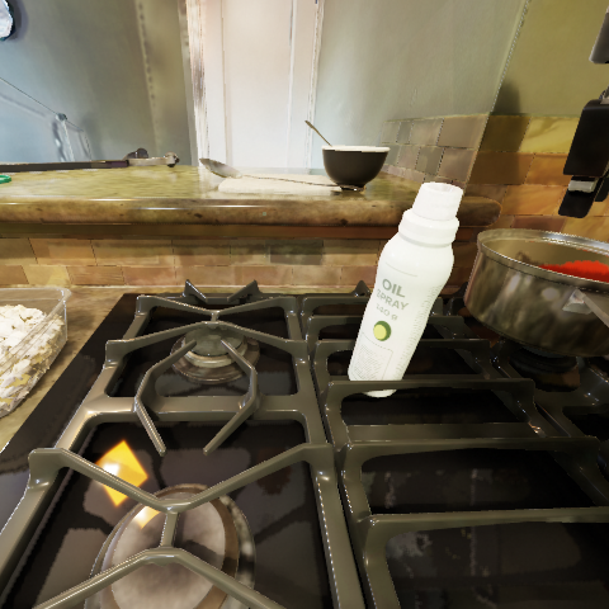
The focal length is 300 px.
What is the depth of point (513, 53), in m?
0.434
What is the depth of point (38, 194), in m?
0.437
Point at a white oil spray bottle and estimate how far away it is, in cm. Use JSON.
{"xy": [415, 248], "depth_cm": 21.8}
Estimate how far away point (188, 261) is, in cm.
55.0
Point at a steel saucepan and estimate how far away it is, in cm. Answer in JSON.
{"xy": [509, 296], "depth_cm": 33.2}
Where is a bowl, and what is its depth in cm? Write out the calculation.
Location: (354, 161)
Opposite edges: (323, 166), (382, 166)
Size in pixels = 382 − 323 = 59 px
True size ≈ 9.7 cm
Distance = focal length × true size / size in pixels = 300 × 9.7 / 59 = 49.3 cm
